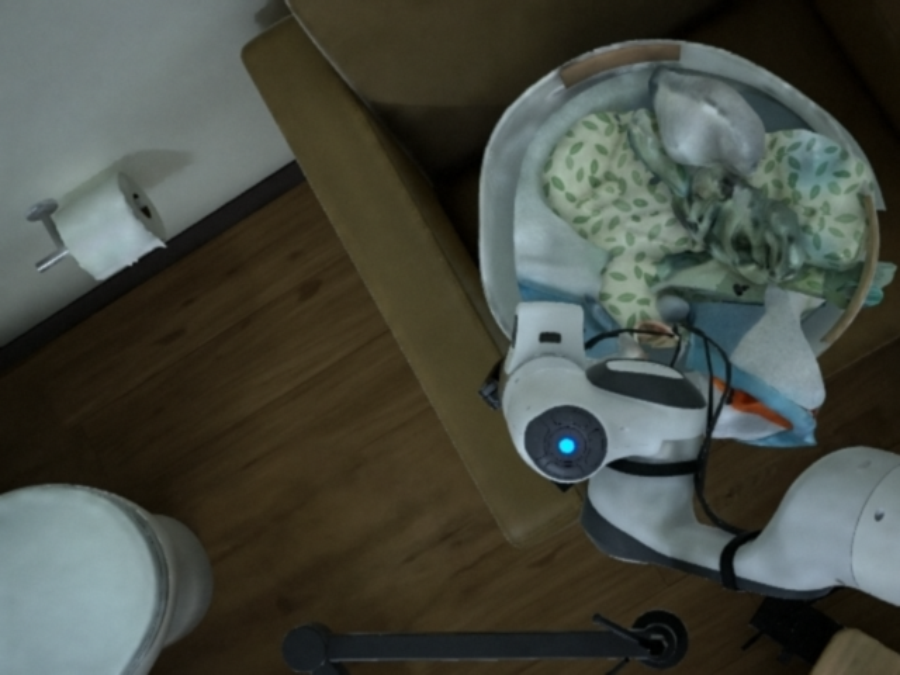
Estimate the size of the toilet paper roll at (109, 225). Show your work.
Physical size ≈ 11.4 cm
Opposite edges: (87, 191), (132, 261)
Apparent size = sqrt((132 - 87)^2 + (261 - 191)^2) = 83 px
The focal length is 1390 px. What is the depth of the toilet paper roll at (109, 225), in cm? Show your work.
Distance = focal length * physical size / apparent size = 1390 * 11.4 / 83 = 190.9 cm
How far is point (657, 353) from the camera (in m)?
1.594
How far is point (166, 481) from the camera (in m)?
2.439
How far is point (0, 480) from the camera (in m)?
2.498
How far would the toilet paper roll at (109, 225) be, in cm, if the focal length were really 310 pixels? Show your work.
Distance = focal length * physical size / apparent size = 310 * 11.4 / 83 = 42.6 cm
